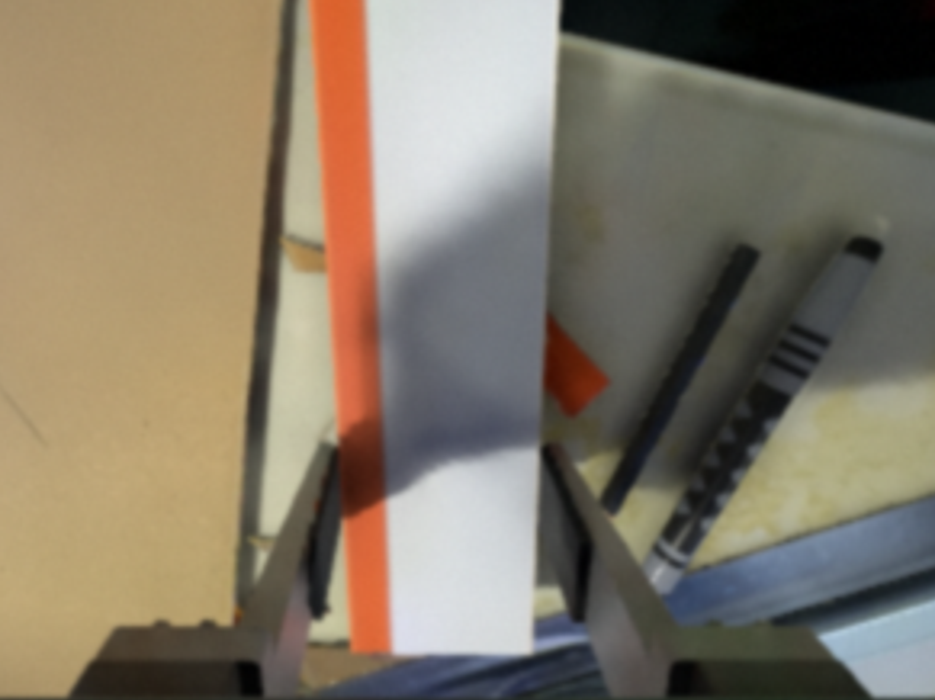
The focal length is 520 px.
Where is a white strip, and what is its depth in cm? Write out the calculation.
Position in the image: (438, 300)
Edges: (331, 325), (545, 317)
Span in the image = sqrt((545 - 331)**2 + (325 - 317)**2) = 214 px
True span ~ 5.8 cm
Depth = focal length * true span / span in the image = 520 * 5.8 / 214 = 14.1 cm
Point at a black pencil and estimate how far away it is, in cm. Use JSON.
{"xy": [708, 329], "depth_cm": 15.9}
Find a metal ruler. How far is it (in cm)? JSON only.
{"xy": [808, 579], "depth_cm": 18.5}
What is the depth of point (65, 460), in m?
0.166
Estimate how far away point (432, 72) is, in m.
0.126
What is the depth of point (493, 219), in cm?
13.4
